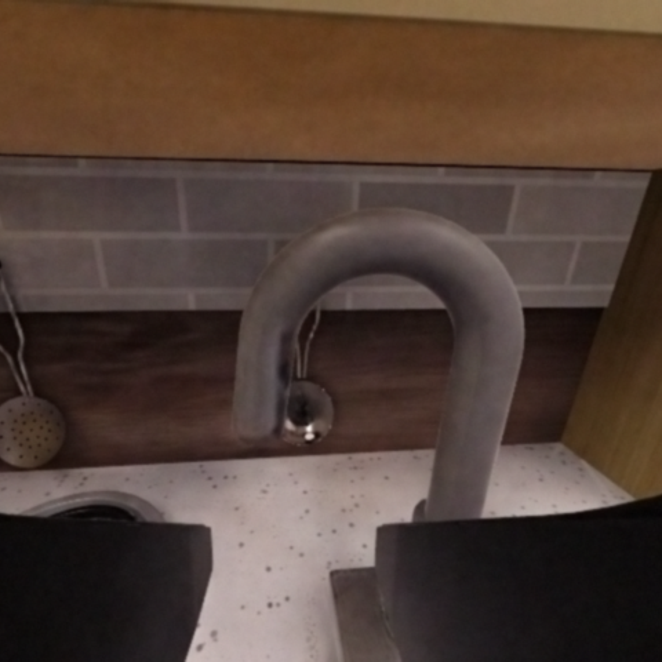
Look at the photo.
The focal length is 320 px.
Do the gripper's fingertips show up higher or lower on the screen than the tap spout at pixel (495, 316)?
lower

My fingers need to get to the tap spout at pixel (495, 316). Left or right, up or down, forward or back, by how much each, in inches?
2.4 inches right; 2.0 inches up; 1.1 inches forward

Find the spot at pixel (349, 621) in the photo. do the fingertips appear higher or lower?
higher

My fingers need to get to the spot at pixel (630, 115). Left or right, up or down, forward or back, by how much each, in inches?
4.7 inches right; 4.7 inches up; 2.4 inches forward

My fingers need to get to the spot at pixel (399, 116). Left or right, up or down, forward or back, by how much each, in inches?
1.5 inches right; 4.8 inches up; 2.5 inches forward

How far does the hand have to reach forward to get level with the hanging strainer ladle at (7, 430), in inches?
approximately 6.0 inches

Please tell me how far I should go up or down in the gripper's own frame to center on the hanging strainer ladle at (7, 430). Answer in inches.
2.0 inches down

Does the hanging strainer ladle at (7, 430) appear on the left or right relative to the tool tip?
left

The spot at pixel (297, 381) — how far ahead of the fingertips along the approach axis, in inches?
approximately 6.8 inches

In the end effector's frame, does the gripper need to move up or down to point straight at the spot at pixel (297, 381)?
down

